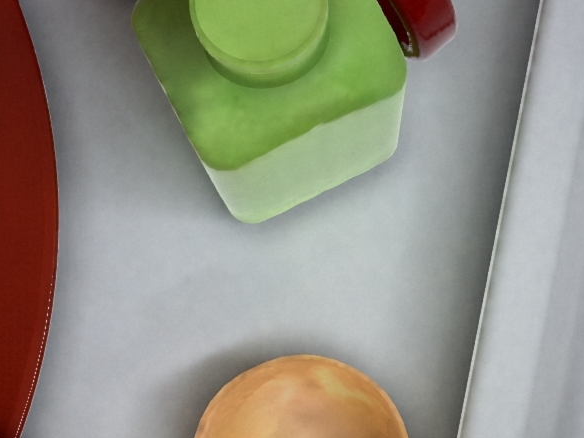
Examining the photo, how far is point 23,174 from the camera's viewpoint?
0.422m

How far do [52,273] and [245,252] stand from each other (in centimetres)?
4.6

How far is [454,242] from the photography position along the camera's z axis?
441mm

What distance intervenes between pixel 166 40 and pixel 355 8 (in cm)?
3.4

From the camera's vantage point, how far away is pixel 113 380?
0.440 m

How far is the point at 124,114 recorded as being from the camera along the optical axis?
446 millimetres

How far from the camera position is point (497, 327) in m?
0.406

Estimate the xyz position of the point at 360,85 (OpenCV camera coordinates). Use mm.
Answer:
(12, -23, 355)

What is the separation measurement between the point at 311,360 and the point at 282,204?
0.037 meters

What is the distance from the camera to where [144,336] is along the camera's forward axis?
44.0 cm

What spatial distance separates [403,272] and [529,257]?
0.133 feet

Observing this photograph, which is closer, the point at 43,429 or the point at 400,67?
the point at 400,67

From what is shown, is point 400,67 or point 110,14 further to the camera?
point 110,14

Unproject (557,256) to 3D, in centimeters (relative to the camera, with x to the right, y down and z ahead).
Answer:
(5.4, 0.8, 40.8)

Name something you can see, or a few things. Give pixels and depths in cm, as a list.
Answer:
- green bottle [245, 44]: 32.4 cm

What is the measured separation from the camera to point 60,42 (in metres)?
0.448

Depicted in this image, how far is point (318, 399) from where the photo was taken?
42.7 cm
